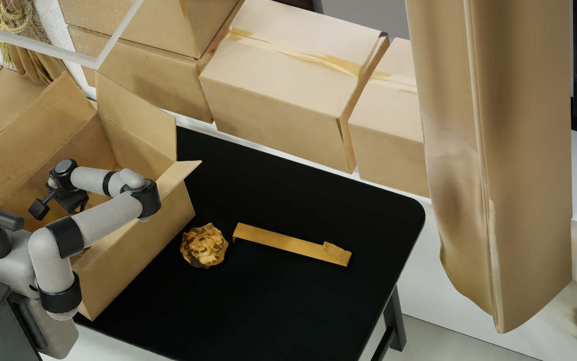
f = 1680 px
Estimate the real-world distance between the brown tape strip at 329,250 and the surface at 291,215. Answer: Around 0.21 m
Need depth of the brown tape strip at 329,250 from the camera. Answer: Around 4.35 m
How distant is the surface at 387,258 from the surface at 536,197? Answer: Around 0.52 m
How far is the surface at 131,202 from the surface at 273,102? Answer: Around 0.60 m
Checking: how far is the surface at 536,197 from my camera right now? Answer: Around 4.03 m
